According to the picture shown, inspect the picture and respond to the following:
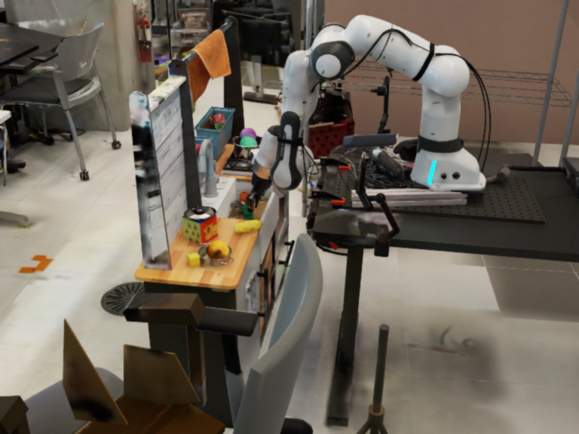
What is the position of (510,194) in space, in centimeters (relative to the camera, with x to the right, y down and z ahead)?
(67.6, -6.8, 203.8)

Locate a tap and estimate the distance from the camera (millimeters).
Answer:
(200, 159), 2181 millimeters

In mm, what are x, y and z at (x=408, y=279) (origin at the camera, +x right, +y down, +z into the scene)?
(529, 279, 2942)

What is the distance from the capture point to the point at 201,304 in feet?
4.733

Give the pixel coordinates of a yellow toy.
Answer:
(250, 224)

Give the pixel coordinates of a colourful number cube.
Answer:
[194, 230]

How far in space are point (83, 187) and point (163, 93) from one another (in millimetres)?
2114

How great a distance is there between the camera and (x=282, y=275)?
287.0 centimetres

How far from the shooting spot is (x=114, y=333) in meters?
2.562

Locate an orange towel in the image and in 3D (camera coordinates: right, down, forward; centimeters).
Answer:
(212, 62), at (-25.8, -52.3, 224.4)

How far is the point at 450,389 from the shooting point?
2.313m

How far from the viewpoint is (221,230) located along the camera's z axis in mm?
2110

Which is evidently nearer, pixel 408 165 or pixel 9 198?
pixel 408 165

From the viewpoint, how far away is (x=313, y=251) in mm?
1045

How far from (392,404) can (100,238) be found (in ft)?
5.547

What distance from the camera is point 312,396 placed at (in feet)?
7.439

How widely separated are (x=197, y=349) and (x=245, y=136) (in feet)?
3.995

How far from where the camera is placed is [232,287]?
5.992 ft

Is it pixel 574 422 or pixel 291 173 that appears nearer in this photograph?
pixel 291 173

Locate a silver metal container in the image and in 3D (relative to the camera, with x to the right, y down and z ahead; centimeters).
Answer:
(202, 250), at (-25.6, 9.9, 195.3)

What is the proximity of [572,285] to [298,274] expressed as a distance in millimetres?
2228

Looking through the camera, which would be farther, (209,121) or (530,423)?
(209,121)
